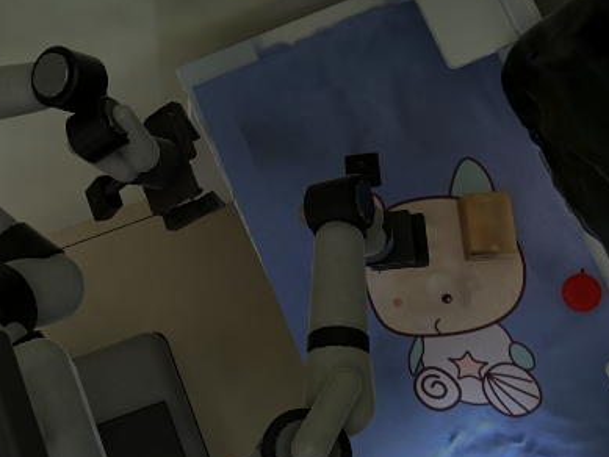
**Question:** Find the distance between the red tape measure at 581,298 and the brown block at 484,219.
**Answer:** Approximately 0.17 metres

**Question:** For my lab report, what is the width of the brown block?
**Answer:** Approximately 0.07 metres

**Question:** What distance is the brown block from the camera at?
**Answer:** Approximately 1.52 metres

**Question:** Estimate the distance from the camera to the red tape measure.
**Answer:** Approximately 1.51 metres

